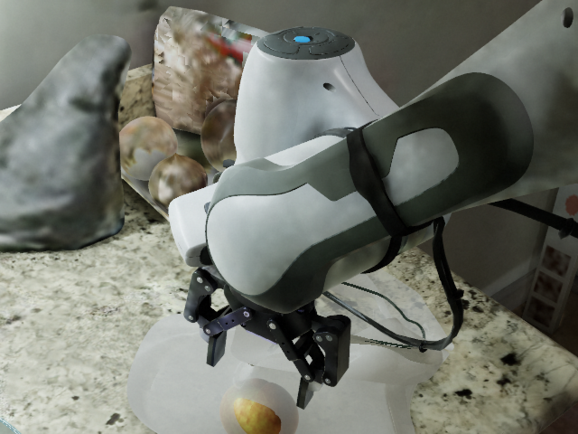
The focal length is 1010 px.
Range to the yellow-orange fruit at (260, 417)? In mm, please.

roughly 902 mm

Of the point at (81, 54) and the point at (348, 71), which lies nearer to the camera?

the point at (348, 71)

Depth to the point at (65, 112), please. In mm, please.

roughly 1098 mm

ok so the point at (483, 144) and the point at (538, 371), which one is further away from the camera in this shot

the point at (538, 371)

